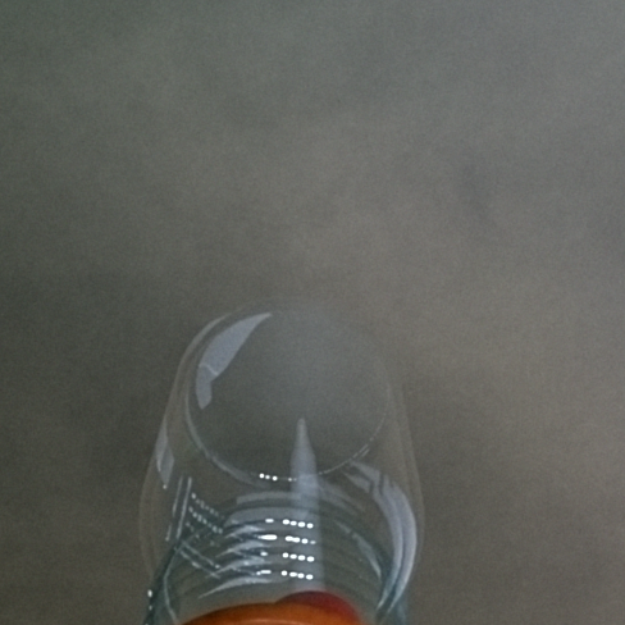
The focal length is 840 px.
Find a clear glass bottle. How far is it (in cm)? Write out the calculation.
Location: (306, 407)
Opposite edges: (141, 544), (420, 557)
Size in pixels = sqrt((420 - 141)^2 + (557 - 544)^2) = 279 px
Actual size ≈ 5.1 cm
Distance = focal length * actual size / size in pixels = 840 * 5.1 / 279 = 15.4 cm
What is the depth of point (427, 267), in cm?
19.4
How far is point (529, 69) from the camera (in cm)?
17.2
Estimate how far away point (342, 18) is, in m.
0.168
